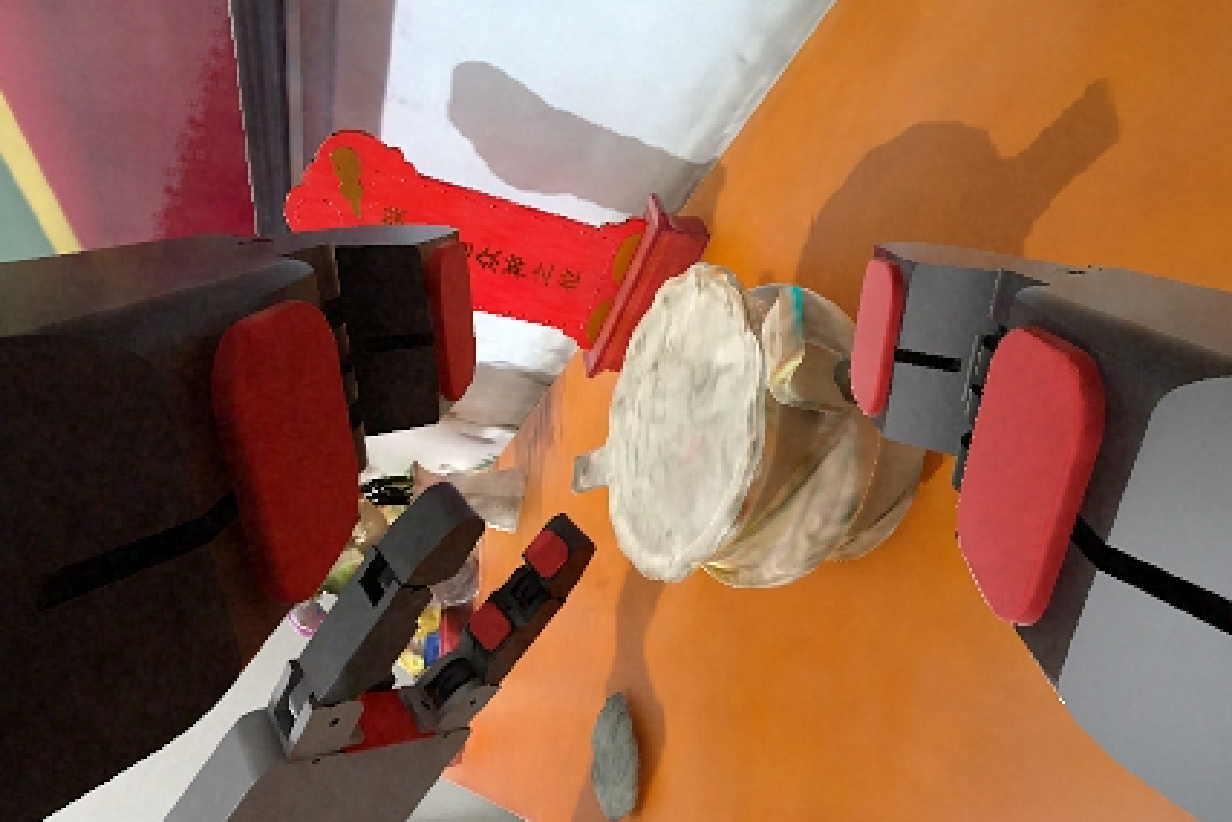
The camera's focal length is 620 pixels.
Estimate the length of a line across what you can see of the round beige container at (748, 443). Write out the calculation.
Physical size ≈ 18.0 cm
Endpoints: (617, 382), (905, 516)
Size in pixels = √((905 - 617)² + (516 - 382)²) = 318 px
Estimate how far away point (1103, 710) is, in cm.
6.3
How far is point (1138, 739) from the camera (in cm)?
6.1
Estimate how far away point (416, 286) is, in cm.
12.3
